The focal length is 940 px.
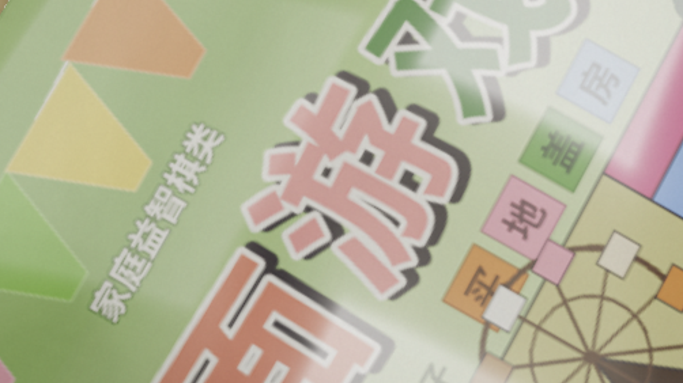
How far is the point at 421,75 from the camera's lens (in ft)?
0.396

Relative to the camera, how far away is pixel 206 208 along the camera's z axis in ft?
0.388

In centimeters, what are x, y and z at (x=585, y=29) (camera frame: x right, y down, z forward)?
(3.1, -2.1, 12.3)

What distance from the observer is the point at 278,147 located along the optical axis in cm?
11.9

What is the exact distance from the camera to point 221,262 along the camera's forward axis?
118 mm

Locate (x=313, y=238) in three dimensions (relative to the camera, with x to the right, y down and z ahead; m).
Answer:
(-0.004, 0.006, 0.119)

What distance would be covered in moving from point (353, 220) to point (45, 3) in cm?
4.9

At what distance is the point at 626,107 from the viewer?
12.3 centimetres

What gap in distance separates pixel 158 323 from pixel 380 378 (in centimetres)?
2.8

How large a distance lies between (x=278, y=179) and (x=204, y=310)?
0.019 metres

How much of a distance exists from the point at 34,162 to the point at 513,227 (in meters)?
0.061

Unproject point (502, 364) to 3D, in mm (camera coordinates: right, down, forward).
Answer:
(20, 21, 120)

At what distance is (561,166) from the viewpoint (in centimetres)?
12.1

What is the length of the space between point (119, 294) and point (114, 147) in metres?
0.019

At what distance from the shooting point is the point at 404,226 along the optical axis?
0.392 ft

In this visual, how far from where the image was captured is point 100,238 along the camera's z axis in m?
0.118

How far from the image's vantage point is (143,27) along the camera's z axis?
0.120 meters

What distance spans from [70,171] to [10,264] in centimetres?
1.4
